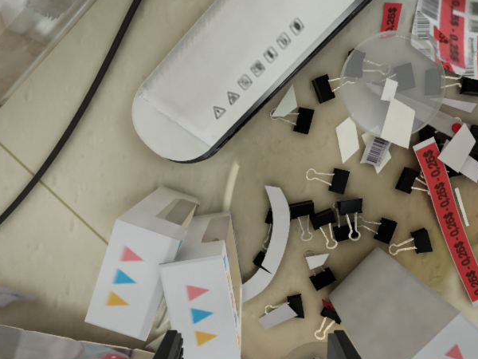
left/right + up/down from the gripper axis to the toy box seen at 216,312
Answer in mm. 25 mm left, 23 mm down
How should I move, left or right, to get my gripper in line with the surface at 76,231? left
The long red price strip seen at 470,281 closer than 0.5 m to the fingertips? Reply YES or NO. YES
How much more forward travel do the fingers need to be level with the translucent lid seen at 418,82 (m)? about 0.193 m
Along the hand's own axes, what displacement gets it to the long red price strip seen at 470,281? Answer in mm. 249 mm right, 65 mm down, 202 mm forward
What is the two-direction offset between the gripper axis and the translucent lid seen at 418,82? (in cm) 16.7 cm right, 14.9 cm up
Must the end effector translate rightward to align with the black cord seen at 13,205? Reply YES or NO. NO
